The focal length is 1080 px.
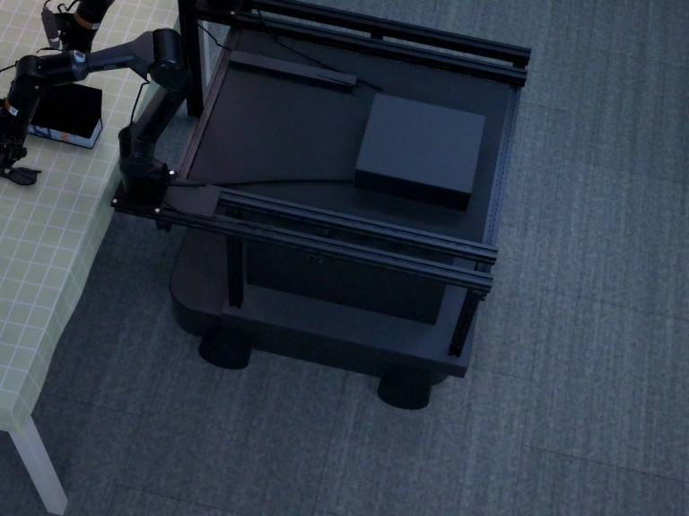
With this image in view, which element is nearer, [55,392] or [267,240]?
[267,240]

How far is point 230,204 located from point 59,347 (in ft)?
2.829

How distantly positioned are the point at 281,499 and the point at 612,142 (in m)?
1.586

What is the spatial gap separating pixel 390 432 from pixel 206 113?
38.78 inches

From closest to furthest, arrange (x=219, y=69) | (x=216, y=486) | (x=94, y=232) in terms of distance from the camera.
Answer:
(x=94, y=232), (x=219, y=69), (x=216, y=486)

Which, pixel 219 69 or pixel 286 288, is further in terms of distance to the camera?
pixel 286 288

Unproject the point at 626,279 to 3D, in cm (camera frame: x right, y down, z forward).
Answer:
(83.3, 6.2, 317.4)

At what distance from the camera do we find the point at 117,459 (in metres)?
2.771

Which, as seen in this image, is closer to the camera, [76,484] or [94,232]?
[94,232]

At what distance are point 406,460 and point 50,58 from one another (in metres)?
1.422

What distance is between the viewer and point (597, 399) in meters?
2.954

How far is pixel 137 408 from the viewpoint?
285.1cm

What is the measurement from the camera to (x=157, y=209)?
2.294 m

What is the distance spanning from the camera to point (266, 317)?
107.81 inches

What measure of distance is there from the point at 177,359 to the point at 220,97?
31.24 inches

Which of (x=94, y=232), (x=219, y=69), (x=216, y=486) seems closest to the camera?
(x=94, y=232)

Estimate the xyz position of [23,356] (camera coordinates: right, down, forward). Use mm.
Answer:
(-622, 191, 2087)

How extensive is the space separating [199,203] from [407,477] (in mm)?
967

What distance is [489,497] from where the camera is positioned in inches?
109.55

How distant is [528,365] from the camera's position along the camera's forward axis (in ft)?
9.831

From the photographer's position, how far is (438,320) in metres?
2.768

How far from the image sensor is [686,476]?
2851 millimetres

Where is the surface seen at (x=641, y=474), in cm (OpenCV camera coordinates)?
(78.7, 57.3, 284.5)
